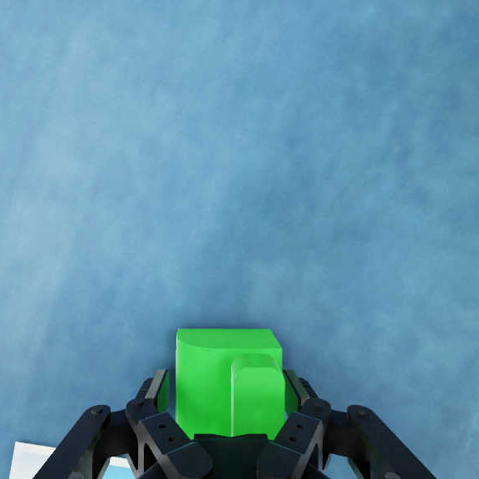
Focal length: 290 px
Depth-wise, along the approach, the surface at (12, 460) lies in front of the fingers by 7 millimeters.
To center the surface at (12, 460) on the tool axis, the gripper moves 144 millimeters to the left and 55 millimeters down.
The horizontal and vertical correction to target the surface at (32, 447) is 131 millimeters to the left and 47 millimeters down.
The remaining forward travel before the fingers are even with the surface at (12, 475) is 7 millimeters.
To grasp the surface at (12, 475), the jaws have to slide left.
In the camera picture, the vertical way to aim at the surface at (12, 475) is down.
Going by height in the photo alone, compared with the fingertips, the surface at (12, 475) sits lower.
